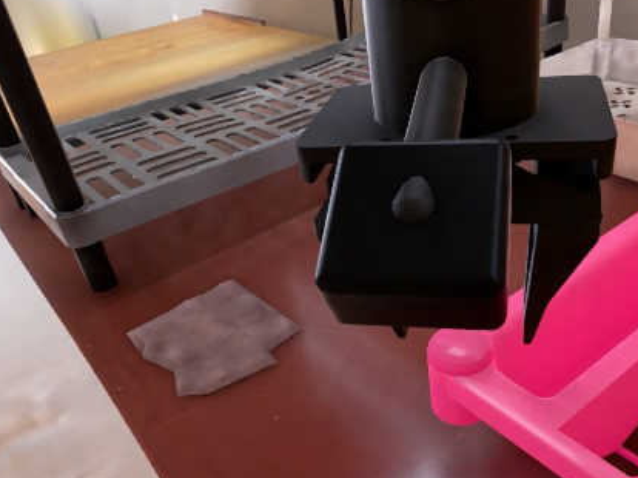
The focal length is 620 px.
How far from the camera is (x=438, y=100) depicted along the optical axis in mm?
163

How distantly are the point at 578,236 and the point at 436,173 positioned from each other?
7.8 centimetres

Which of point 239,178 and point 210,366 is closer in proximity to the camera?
point 210,366

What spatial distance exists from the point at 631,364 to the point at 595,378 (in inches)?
0.70

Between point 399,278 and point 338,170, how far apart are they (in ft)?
0.114

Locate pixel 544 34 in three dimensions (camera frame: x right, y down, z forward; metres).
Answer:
(0.252, -0.228, 0.681)

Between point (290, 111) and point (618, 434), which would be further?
point (290, 111)

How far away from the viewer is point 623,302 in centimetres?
33.7

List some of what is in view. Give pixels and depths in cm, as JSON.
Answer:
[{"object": "grey shoe rack", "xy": [40, 191], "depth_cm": 51.4}, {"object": "grey cloth", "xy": [191, 335], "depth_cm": 41.8}, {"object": "pink plastic rack", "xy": [449, 361], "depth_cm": 26.2}]

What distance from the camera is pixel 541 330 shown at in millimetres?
301

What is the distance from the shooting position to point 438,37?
0.179 meters

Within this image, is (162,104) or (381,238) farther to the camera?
(162,104)

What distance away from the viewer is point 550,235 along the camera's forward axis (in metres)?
0.194

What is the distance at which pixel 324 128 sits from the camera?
0.218 metres

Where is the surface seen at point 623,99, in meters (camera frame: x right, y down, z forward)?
(0.328, -0.151, 0.648)

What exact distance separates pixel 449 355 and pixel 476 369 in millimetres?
13

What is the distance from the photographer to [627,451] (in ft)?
0.915

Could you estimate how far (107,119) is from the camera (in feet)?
2.141
